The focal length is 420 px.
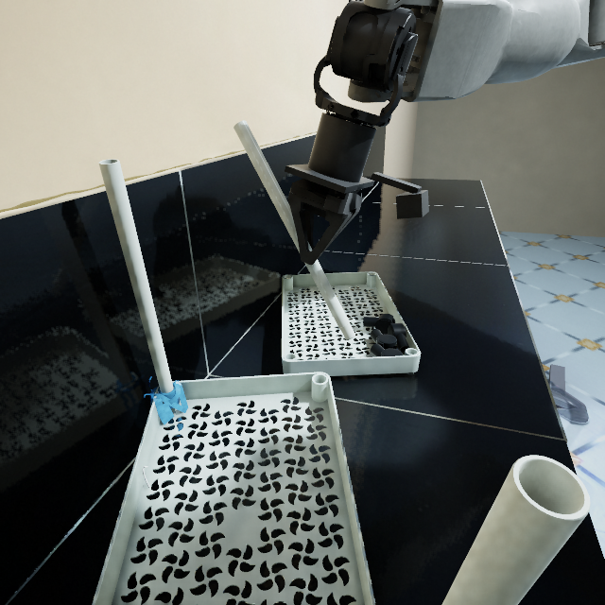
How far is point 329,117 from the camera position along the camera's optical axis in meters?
0.404

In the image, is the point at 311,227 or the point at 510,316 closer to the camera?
the point at 311,227

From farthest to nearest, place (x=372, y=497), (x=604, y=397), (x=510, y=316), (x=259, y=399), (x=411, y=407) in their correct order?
1. (x=604, y=397)
2. (x=510, y=316)
3. (x=411, y=407)
4. (x=259, y=399)
5. (x=372, y=497)

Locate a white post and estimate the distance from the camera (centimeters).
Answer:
[559,500], 10.0 centimeters

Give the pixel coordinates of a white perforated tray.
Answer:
[249, 531]

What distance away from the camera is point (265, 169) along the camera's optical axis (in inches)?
18.46

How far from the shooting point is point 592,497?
4.557 ft

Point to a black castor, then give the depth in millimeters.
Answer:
[395, 328], 669 millimeters

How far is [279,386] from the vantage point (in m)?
0.508

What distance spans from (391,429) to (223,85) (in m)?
0.518

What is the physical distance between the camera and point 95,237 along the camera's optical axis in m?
0.394

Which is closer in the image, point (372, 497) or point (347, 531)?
point (347, 531)

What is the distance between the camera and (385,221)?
1404mm

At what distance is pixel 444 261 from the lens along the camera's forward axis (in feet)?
3.448

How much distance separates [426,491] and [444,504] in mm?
21

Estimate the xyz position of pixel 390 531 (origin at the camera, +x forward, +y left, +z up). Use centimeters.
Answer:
(39.7, -8.3, -21.6)

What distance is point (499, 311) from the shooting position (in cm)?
80.0

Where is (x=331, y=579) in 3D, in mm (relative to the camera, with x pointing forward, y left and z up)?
(359, -24, -235)

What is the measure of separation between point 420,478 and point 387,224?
1.031m

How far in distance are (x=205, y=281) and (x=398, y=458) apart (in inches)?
13.41
